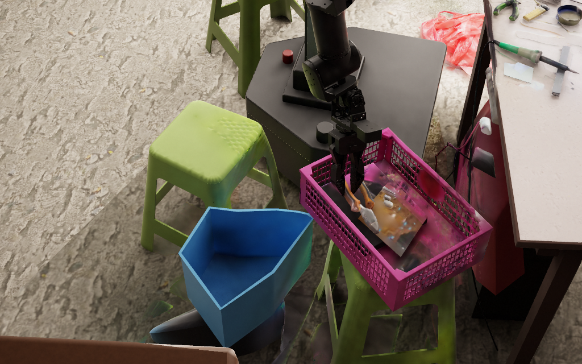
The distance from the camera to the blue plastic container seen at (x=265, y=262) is 2.32 metres.
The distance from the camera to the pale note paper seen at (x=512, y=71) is 1.95 metres.
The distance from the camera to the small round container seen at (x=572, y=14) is 2.07 metres.
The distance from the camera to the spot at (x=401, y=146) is 2.09 metres.
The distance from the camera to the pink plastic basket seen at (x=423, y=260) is 1.99 metres.
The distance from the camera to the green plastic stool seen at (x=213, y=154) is 2.27 metres.
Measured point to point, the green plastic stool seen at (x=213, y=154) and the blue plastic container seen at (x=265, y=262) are 0.35 metres apart.
